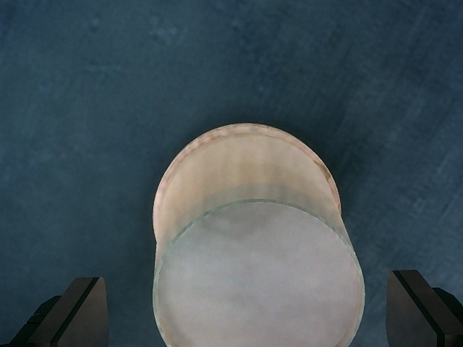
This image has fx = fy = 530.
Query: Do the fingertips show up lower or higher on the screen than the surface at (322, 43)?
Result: lower
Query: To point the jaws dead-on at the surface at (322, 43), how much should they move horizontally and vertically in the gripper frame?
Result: right: 2.9 centimeters and up: 7.2 centimeters
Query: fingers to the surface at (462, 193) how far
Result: 11.6 centimeters
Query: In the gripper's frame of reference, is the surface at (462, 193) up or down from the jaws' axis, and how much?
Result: up: 1.3 centimeters
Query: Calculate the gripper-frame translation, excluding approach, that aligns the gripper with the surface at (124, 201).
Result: left: 5.0 centimeters and up: 0.9 centimeters
